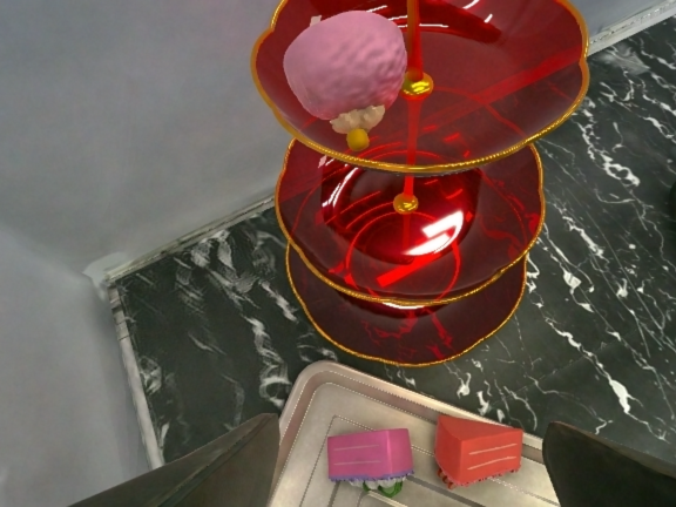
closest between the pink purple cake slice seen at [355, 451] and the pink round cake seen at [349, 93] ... The pink round cake.
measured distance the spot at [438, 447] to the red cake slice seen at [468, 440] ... 4 cm.
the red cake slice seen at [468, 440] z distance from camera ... 27 cm.
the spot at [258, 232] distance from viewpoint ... 44 cm.
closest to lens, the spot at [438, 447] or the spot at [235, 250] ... The spot at [438, 447].
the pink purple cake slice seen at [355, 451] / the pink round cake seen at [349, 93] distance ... 27 cm.
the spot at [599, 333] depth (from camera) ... 33 cm.
